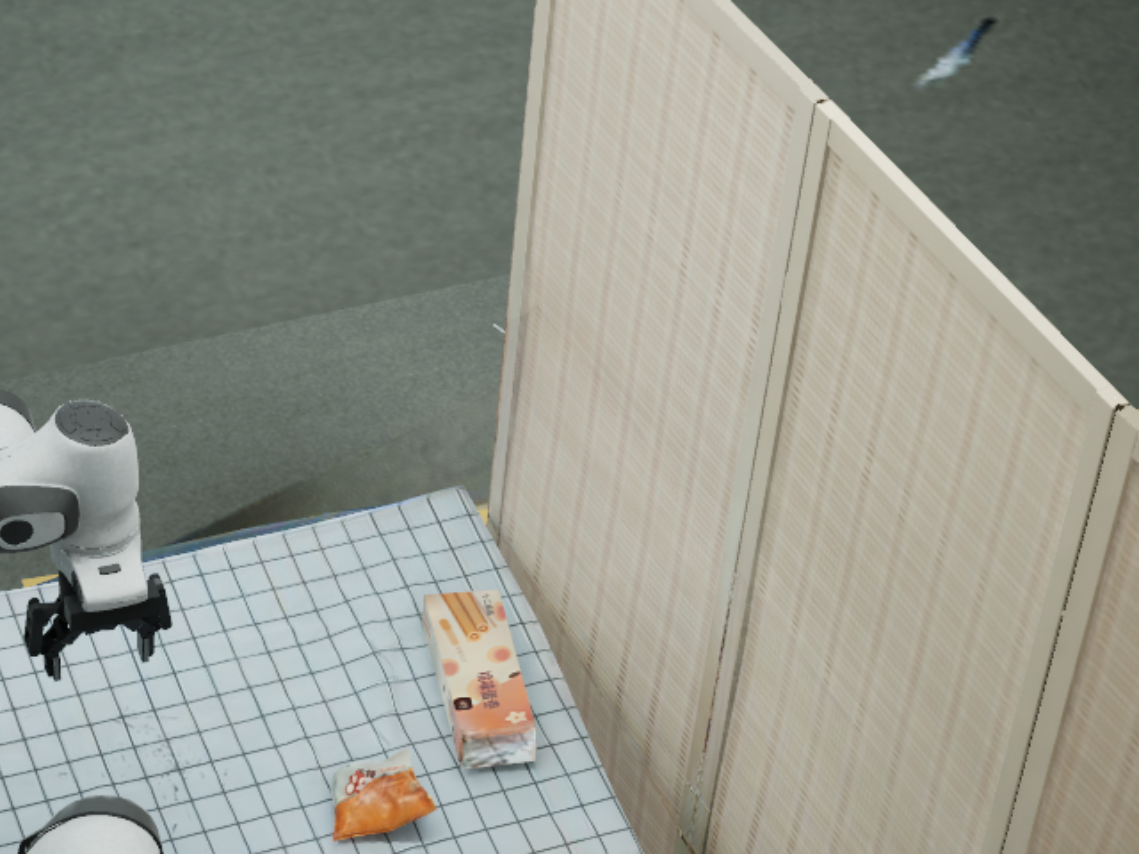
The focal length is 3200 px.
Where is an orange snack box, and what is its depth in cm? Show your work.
Position in the image: (490, 668)
Edge pixels: (439, 688), (519, 667)
Apparent size = √((519 − 439)² + (688 − 667)²) = 83 px
Physical size ≈ 9.4 cm
Depth = focal length × physical size / apparent size = 3200 × 9.4 / 83 = 362.4 cm
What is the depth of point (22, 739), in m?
3.600
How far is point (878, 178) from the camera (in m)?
2.908
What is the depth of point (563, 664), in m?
3.877
